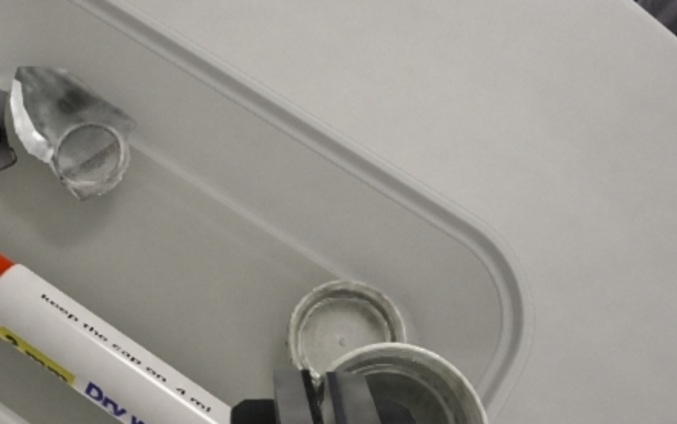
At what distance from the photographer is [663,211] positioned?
0.270m

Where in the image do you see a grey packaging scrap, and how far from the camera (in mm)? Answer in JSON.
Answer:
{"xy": [59, 123], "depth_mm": 240}

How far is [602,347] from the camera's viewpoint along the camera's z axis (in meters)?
0.259

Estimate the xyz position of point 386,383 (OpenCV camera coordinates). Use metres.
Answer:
(0.008, 0.031, 0.163)

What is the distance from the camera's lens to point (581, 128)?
10.74 inches

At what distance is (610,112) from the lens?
0.275m

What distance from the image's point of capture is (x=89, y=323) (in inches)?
8.89

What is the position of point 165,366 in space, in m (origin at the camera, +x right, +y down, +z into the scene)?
(-0.045, 0.040, 0.228)

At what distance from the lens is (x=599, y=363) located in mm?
258

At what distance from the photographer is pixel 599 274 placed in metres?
0.263

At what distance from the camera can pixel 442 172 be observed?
0.869ft
